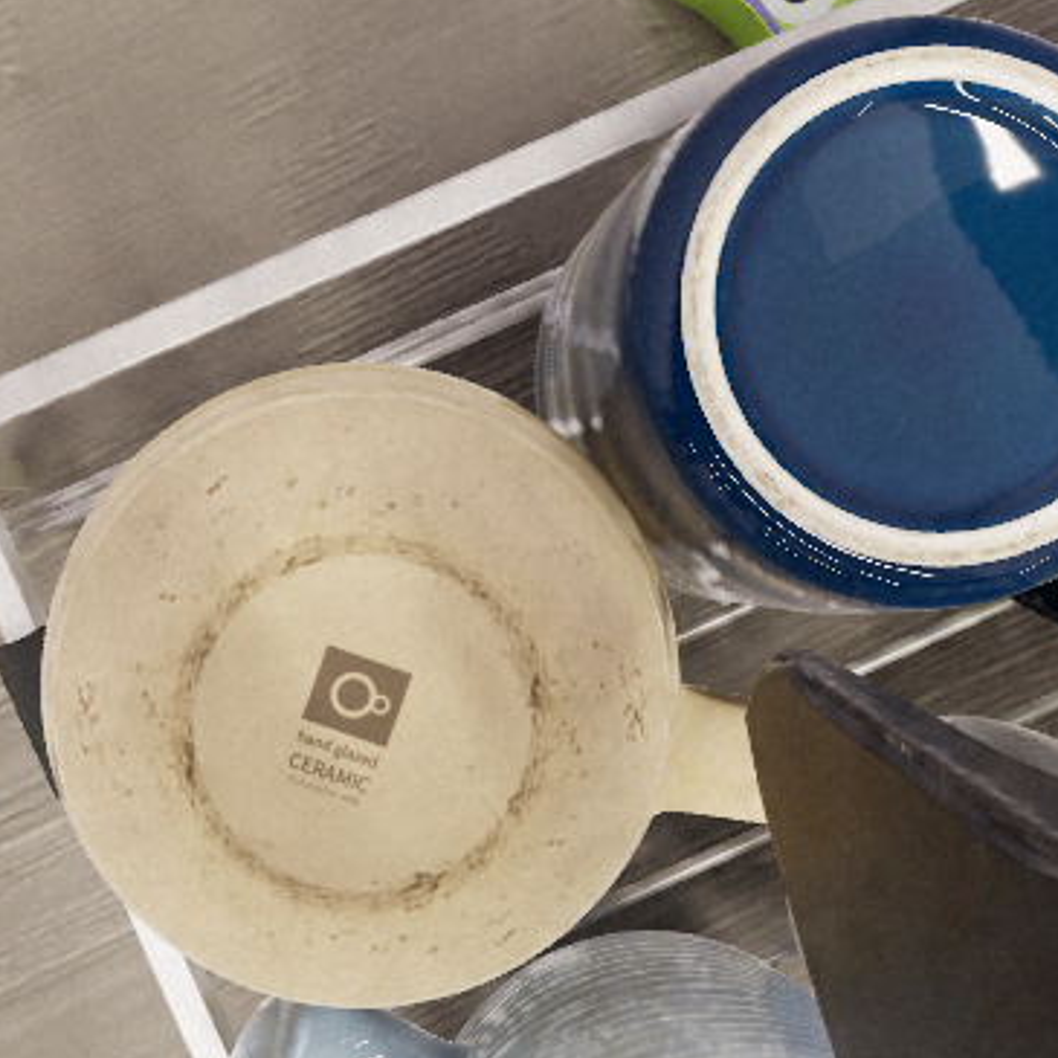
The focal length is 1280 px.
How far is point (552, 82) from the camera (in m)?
0.30
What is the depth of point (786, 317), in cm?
17.4
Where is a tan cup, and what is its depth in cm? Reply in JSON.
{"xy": [265, 740], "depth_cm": 17.0}
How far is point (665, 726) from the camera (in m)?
0.19
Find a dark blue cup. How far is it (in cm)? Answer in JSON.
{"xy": [969, 294], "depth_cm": 17.5}
